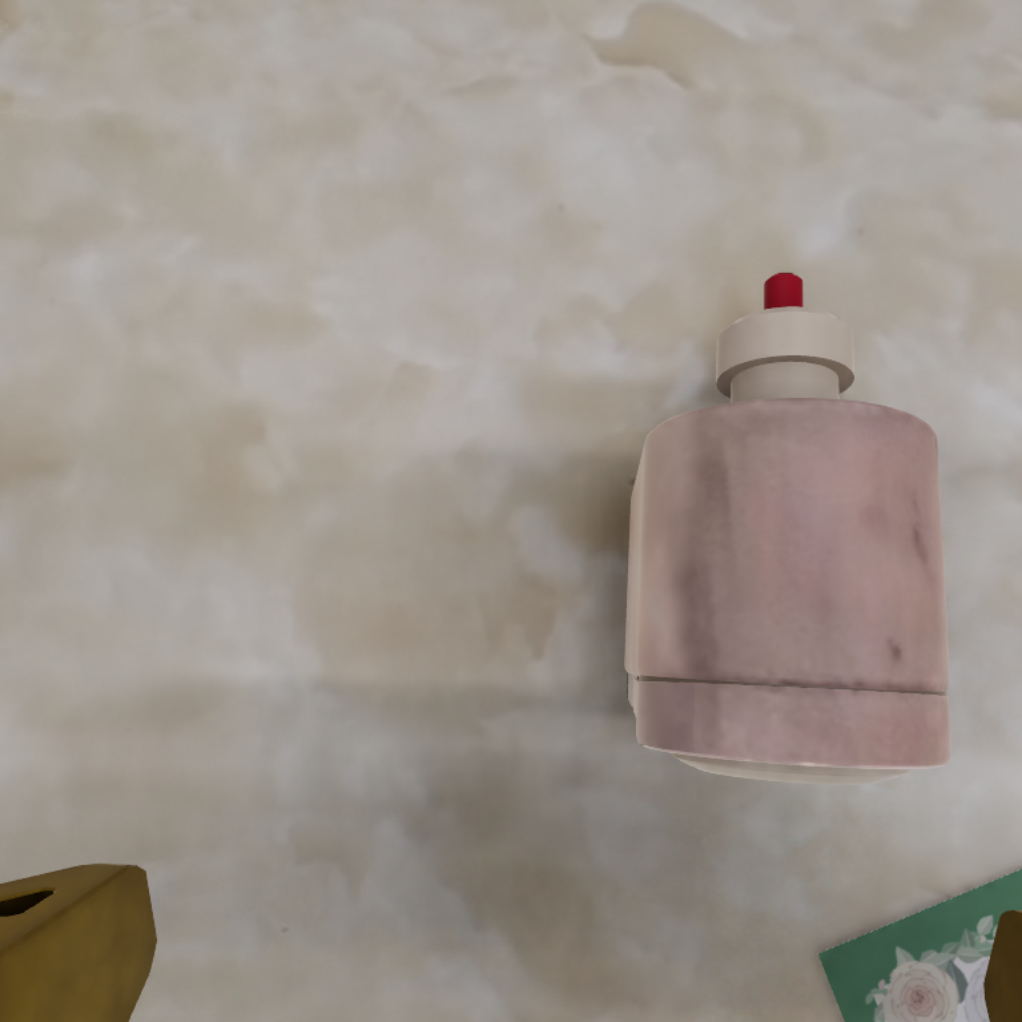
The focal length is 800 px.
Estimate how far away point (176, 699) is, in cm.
21.3
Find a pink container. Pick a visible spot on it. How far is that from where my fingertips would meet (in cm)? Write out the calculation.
Where the fingertips would meet: pixel (568, 926), depth ≈ 9.0 cm
Pink container: pixel (819, 568), depth ≈ 12.7 cm
Ahead = object depth - fingertip depth = 12.7 - 9.0 = 3.7 cm
Right of the fingertips ≈ 3.9 cm
Down from the fingertips ≈ -3.8 cm
Total distance = √(ahead² + right² + down²) = √(3.7² + 3.9² + (-3.8)²) = 6.6 cm
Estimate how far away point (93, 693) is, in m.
0.213
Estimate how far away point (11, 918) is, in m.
0.072
